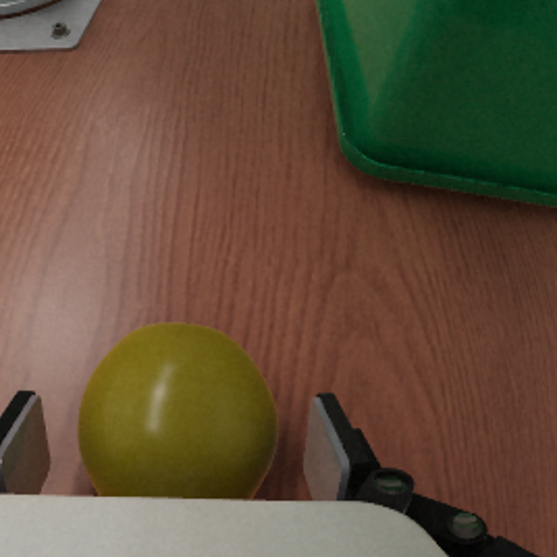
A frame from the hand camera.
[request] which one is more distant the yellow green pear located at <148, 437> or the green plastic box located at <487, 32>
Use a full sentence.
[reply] Of the yellow green pear located at <148, 437> and the green plastic box located at <487, 32>, the one with the larger depth is the green plastic box.
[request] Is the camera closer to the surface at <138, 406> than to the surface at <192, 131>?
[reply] yes
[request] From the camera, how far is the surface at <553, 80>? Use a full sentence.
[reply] The distance between the lens and the surface at <553, 80> is 21.8 centimetres.
